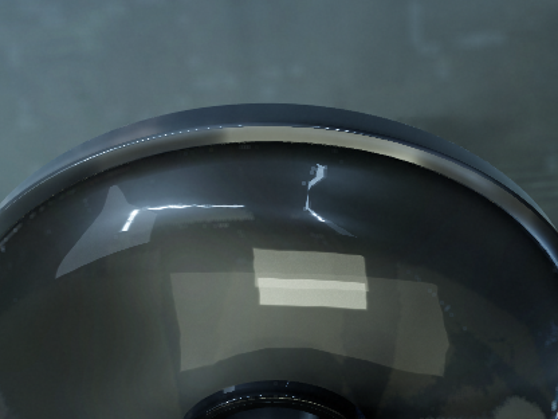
Between point (246, 73) and point (191, 204), the one that comes first in depth is point (191, 204).
Between point (258, 105) and point (318, 62), the one that comes first in depth is point (258, 105).
Relative to the camera, the large black pot lid located at (309, 243) sits at a depth of 6.9 centimeters.
The large black pot lid located at (309, 243) lies at a distance from point (231, 324) of about 1.8 centimeters.
